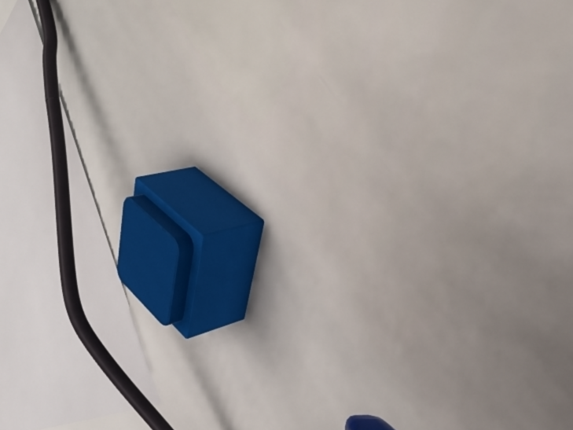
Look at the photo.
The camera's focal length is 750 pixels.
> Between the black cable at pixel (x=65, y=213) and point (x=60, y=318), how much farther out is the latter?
83 mm
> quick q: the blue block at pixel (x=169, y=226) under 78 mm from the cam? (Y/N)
N
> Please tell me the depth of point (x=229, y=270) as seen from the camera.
188 mm
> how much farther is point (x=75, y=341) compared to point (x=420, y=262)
143 mm
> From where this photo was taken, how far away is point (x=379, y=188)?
157 mm
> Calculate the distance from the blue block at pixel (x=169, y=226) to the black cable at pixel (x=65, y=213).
54 mm
